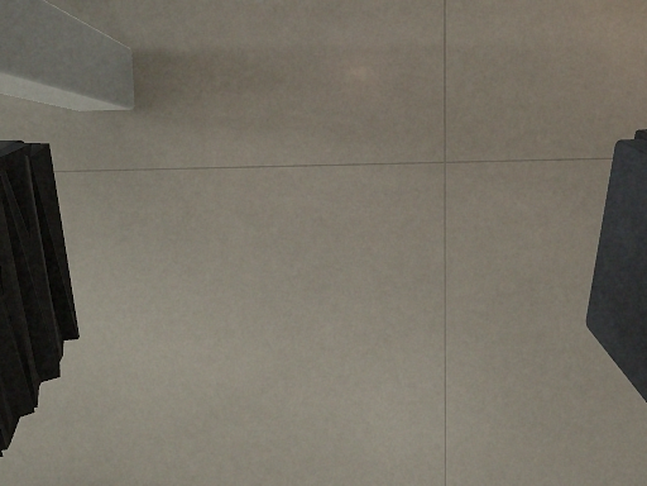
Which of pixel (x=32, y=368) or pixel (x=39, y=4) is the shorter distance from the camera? Pixel (x=32, y=368)
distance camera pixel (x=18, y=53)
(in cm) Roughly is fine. 47 cm
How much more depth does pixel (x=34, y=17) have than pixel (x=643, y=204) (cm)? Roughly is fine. 42 cm
